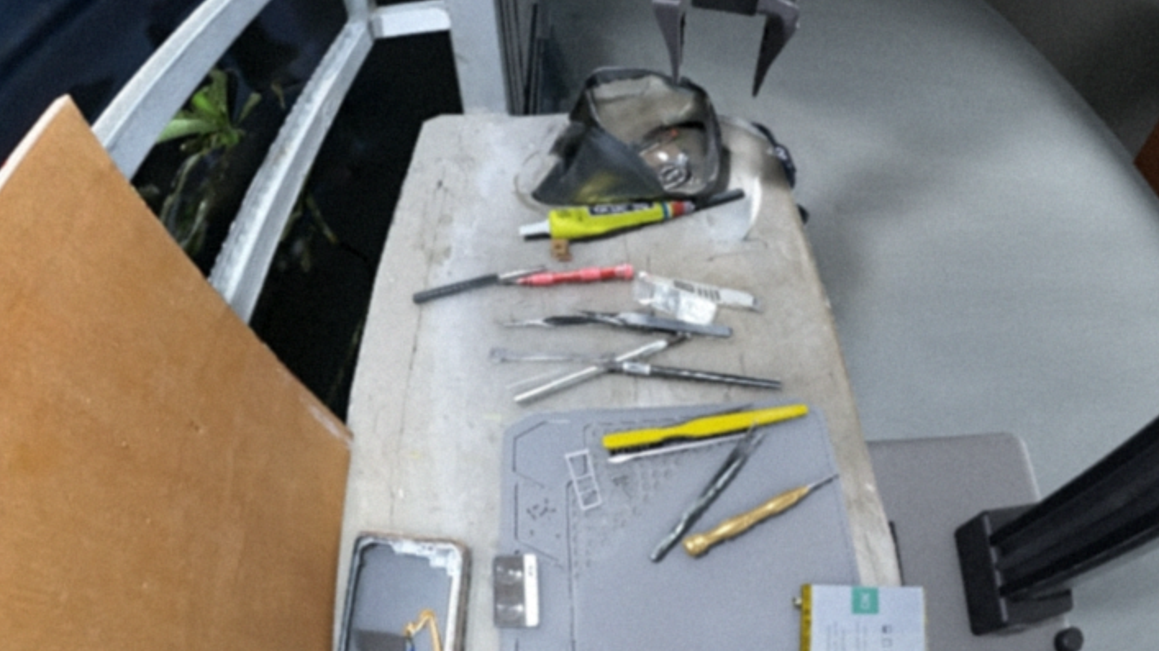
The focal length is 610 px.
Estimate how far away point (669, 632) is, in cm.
33.9
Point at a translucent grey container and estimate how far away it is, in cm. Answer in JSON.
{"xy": [622, 95], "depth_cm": 56.4}
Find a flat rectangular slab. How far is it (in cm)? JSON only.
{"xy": [845, 612], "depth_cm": 33.8}
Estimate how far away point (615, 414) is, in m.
0.42
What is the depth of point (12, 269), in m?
0.13
